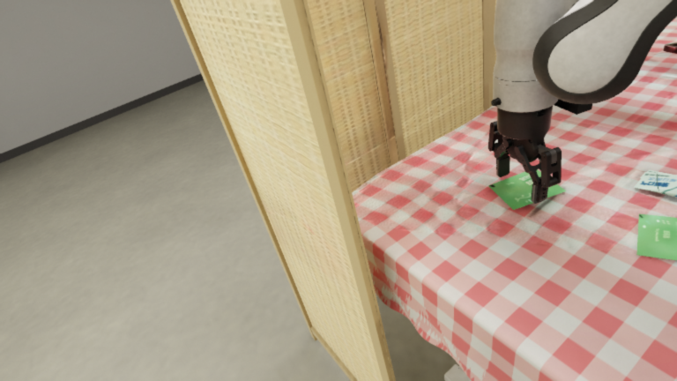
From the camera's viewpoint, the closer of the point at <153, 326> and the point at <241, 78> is the point at <241, 78>.
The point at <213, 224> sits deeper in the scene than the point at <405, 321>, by 75 centimeters.
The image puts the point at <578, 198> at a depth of 62 centimeters.
